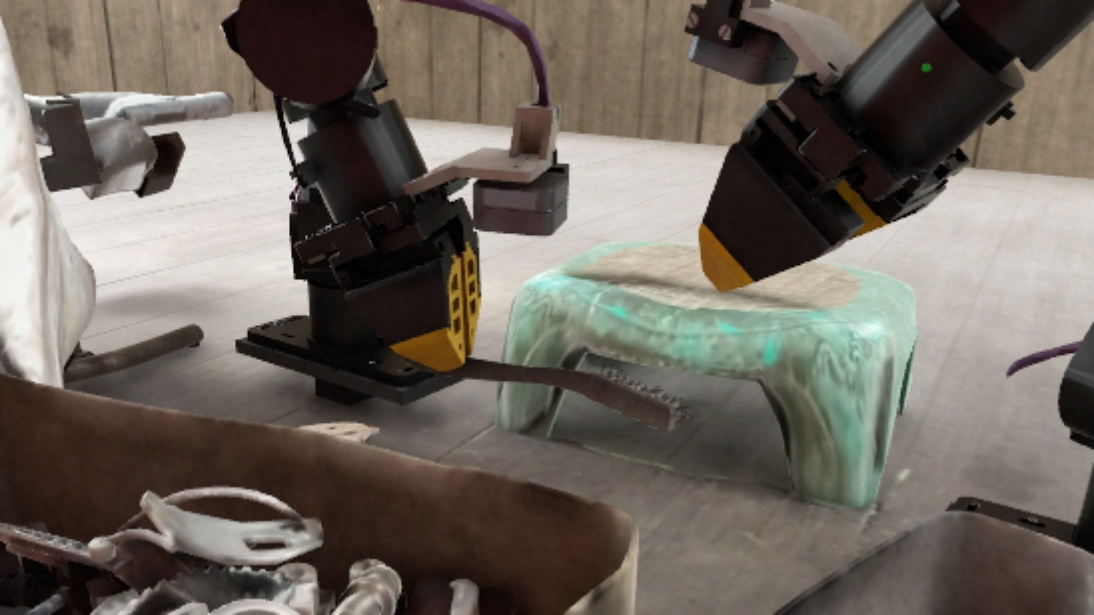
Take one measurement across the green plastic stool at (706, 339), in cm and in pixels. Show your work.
Actual size ≈ 31.0 cm
Endpoints: (527, 281), (906, 404)
Apparent size = √((906 − 527)² + (404 − 281)²) = 398 px
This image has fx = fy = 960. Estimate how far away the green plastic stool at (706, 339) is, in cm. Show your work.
Distance = focal length × actual size / apparent size = 960 × 31.0 / 398 = 74.8 cm
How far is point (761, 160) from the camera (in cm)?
40.6
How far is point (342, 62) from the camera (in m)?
0.404
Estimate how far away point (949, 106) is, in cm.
37.8
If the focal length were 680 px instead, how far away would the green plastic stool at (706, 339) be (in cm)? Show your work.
Distance = focal length × actual size / apparent size = 680 × 31.0 / 398 = 53.0 cm
